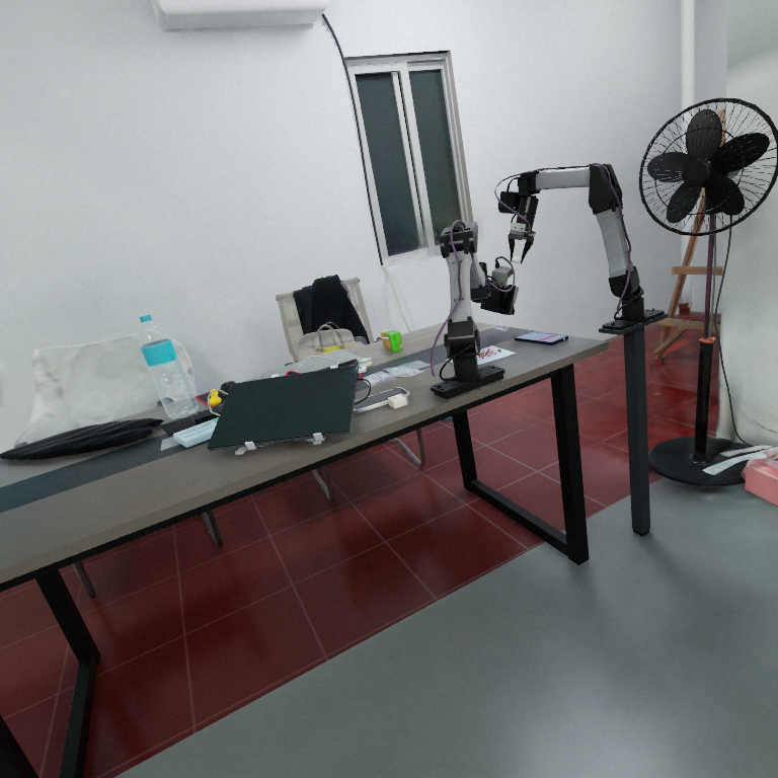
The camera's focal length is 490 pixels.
Operator: The clear water bottle at column 181, row 393 — how long is it?
Robot: Approx. 0.31 meters.
Operator: Does the clear water bottle at column 181, row 393 or the dark laptop at column 297, row 408 sit farther from the camera?
Robot: The clear water bottle.
Operator: Could you work out the distance between the dark laptop at column 297, row 408 and the clear water bottle at column 181, row 393?
Robot: Approx. 0.52 meters.
